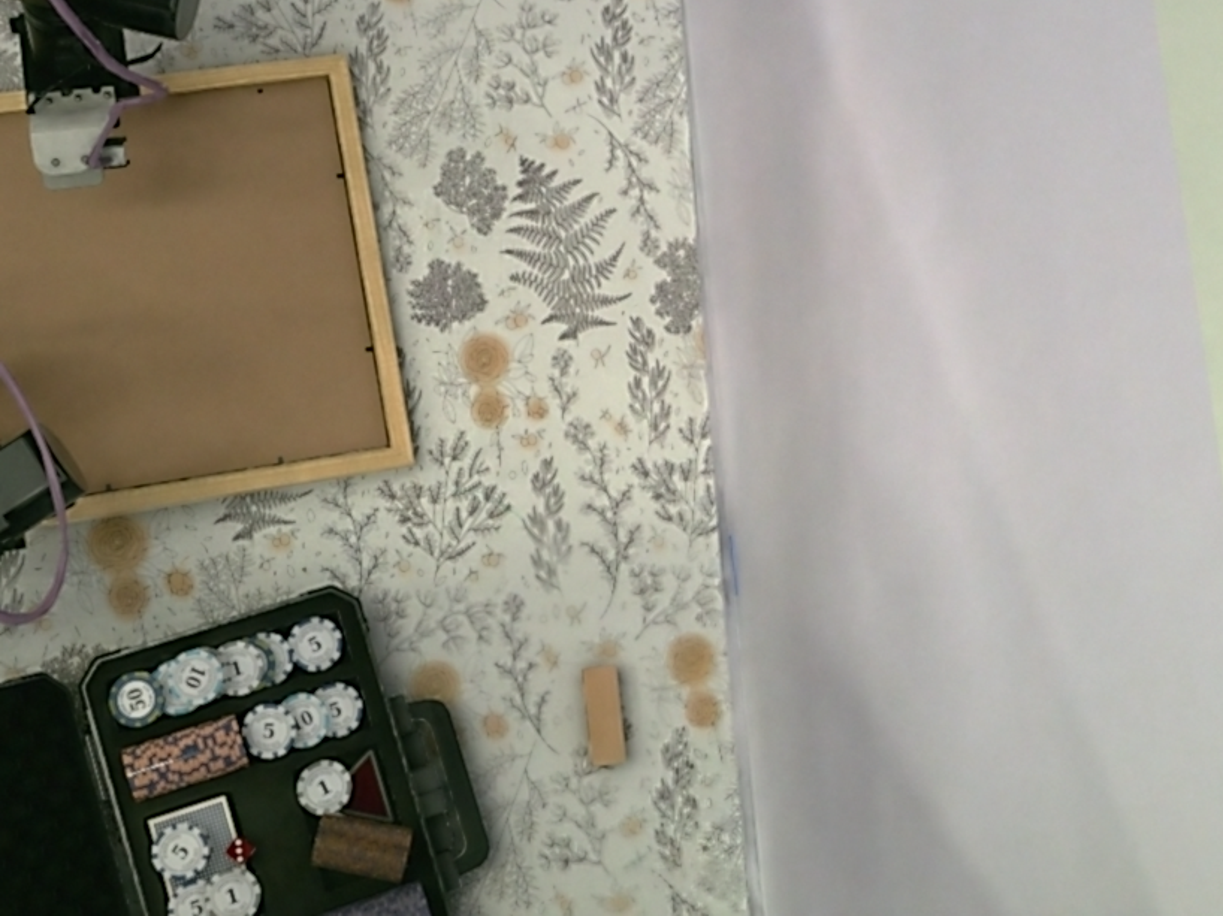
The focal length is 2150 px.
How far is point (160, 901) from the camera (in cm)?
155.1
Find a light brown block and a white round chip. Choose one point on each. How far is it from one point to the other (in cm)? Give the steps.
Light brown block: pixel (598, 677), depth ≈ 167.7 cm
White round chip: pixel (272, 731), depth ≈ 159.0 cm
Difference across the image ≈ 23.6 cm
Depth difference = 167.7 - 159.0 = 8.7 cm
Straight-line distance = sqrt(difference across the image^2 + depth difference^2) = sqrt(23.6^2 + 8.7^2) = 25.2 cm
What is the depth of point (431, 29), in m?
1.768
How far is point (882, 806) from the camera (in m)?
1.338
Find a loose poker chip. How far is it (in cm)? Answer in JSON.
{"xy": [127, 703], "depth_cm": 157.3}
